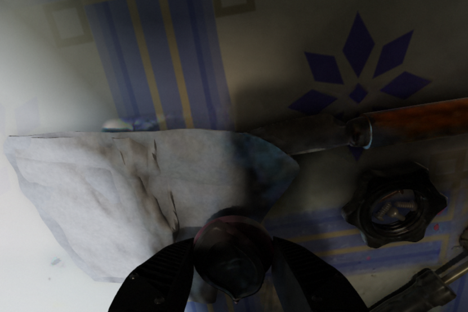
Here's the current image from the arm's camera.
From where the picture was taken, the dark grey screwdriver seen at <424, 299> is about 20.5 cm away.
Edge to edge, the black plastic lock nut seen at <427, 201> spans 6.2 cm.
